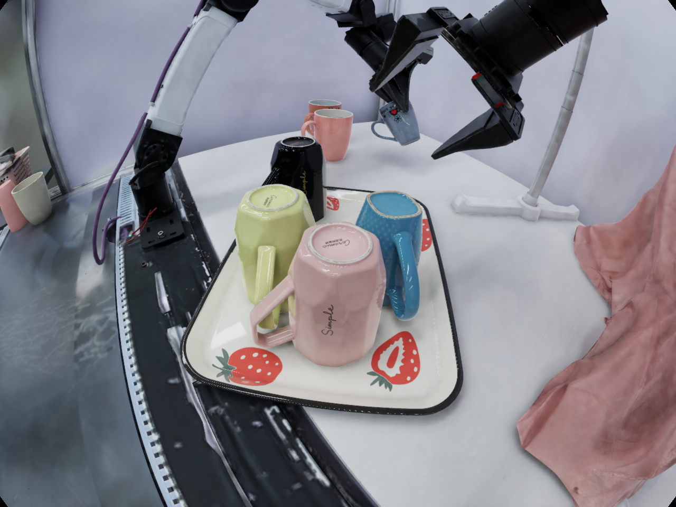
Let me know the depth of the grey blue mug seen at 398,121. Give it in mm. Use a full sentence. Answer: The range from the camera to the grey blue mug seen at 398,121 is 513 mm.
What's the camera depth reading for the cream cup seen at 32,206? Give it in mm. Use a full sentence. Answer: The camera's distance to the cream cup seen at 32,206 comes out to 352 mm.
In terms of distance from the camera, does the coral pink mug seen at 327,128 exceed the light pink mug seen at 320,310? (Y/N) Answer: Y
How far do you reckon the coral pink mug seen at 327,128 is from the cream cup seen at 32,206? Give it in mm. Use a full sentence. Answer: The coral pink mug seen at 327,128 and the cream cup seen at 32,206 sit about 670 mm from each other.
What's the distance to the point at 209,367 from the camera position? Give it in mm. Use a full sentence. Answer: The range from the camera to the point at 209,367 is 231 mm.
is the point at 457,405 more distant from the lens than the point at 609,274
(Y/N) Answer: N
Does the point at 240,336 or the point at 162,476 sit farther from the camera? Use a full sentence. Answer: Of the point at 240,336 and the point at 162,476, the one with the larger depth is the point at 240,336.
